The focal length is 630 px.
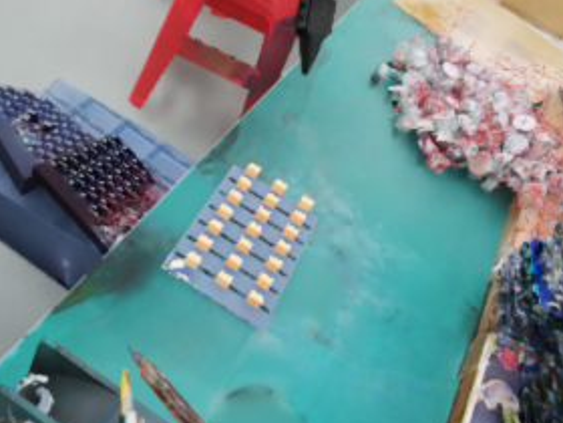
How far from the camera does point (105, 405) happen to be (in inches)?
10.94

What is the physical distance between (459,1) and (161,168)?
0.579 m

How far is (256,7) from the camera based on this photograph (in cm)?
166.3

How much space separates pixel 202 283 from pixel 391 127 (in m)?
0.389

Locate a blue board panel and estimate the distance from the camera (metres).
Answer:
(286, 264), 0.572 metres

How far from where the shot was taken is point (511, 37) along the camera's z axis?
1.103 meters

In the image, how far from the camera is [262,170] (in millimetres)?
650

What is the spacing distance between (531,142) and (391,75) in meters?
0.194

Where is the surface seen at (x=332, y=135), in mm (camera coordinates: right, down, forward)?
(51, -80, 748)

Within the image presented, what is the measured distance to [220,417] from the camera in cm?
43.9

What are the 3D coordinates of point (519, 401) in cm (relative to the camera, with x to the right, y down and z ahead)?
(19.5, 16.2, 56.2)

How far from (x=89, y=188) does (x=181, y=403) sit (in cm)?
88.7

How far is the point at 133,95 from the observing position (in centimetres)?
183.1

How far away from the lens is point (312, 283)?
57.6 centimetres

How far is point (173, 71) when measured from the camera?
2.044m
